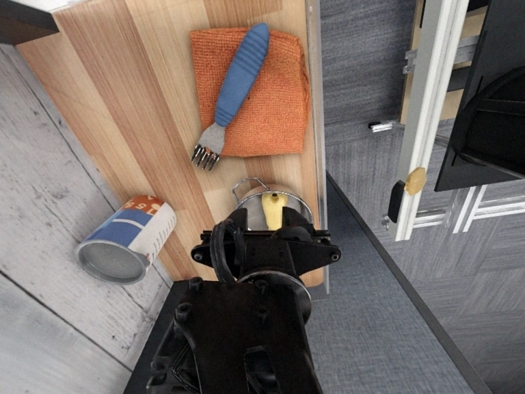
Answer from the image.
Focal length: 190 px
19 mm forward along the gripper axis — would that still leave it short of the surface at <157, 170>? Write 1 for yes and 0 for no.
1
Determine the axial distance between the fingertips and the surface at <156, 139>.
34 mm
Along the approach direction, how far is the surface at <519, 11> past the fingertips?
9 mm
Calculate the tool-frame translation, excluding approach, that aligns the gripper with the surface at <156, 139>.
114 mm to the left / 73 mm up
